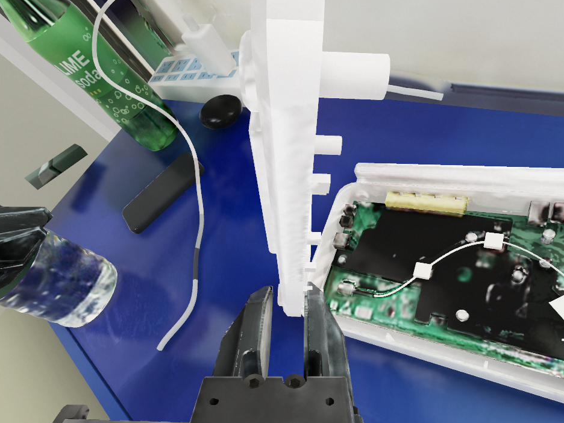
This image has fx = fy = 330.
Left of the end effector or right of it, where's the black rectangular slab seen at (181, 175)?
Left
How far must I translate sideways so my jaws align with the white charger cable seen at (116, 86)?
18.5 centimeters to the left
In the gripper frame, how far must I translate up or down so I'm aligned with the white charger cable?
7.1 centimeters up
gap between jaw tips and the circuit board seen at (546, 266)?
15.1 centimeters
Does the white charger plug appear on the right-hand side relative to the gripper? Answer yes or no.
No
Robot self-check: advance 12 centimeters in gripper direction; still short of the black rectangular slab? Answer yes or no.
Yes
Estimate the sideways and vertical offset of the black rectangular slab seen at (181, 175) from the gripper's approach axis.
13.8 centimeters to the left and 2.5 centimeters down
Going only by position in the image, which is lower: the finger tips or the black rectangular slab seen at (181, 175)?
The finger tips
